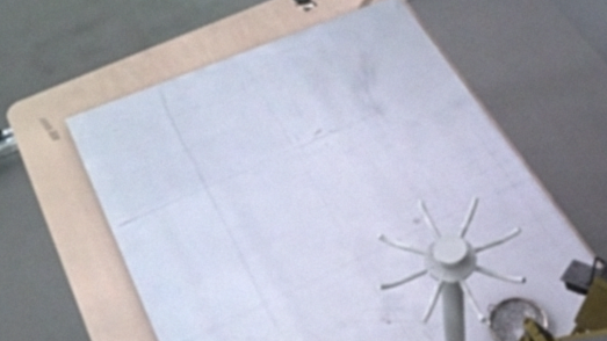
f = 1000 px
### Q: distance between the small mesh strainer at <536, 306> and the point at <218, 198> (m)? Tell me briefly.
~0.4m

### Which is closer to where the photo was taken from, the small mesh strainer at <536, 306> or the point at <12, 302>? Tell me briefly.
The small mesh strainer at <536, 306> is closest.

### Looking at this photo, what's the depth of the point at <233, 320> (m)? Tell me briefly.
Roughly 1.2m.

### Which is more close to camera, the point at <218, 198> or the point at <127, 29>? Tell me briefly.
The point at <218, 198> is nearer.

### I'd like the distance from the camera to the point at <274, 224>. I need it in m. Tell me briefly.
Depth: 1.3m.

